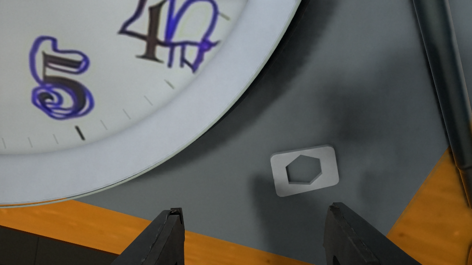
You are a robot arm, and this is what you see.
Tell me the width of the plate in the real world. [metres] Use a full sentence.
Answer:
The plate is roughly 0.030 meters across.
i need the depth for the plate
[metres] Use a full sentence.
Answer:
The range from the camera to the plate is 0.168 meters.
